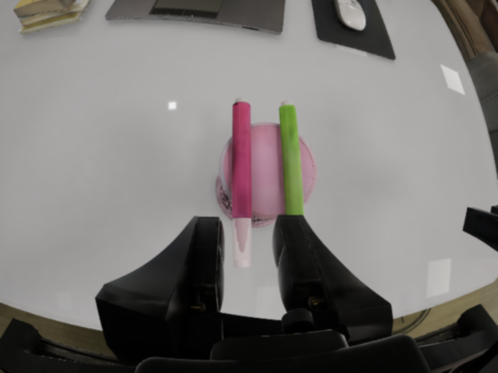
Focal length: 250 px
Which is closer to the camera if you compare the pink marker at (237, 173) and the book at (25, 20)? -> The pink marker is closest.
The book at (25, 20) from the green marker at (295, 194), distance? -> Close to 55.8 cm.
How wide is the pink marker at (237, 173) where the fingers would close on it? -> About 1.4 cm.
